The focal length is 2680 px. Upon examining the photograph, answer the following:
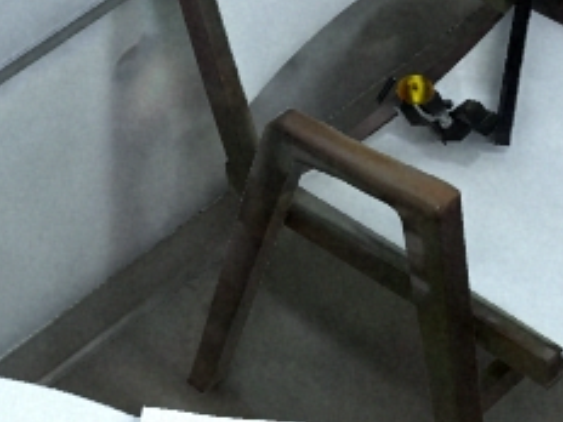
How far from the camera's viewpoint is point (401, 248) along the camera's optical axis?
2842 millimetres

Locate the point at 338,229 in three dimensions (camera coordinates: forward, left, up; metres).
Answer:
(2.870, -0.061, -0.019)

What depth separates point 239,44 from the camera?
2867 mm

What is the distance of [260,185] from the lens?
9.318ft

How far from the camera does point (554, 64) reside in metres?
3.056

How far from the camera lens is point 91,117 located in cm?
300.0

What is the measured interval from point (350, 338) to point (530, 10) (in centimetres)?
49.6

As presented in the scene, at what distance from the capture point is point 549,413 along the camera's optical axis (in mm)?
3222

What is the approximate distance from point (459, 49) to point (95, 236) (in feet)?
1.582

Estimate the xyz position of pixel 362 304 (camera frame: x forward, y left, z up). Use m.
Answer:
(3.329, -0.101, -0.116)

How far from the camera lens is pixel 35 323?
316.5 centimetres

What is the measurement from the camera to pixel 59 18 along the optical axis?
2830 mm

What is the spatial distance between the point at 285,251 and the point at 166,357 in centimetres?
22.3

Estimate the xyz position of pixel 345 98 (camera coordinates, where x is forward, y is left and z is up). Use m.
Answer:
(3.401, -0.081, 0.143)

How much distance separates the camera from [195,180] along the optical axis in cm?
324.6
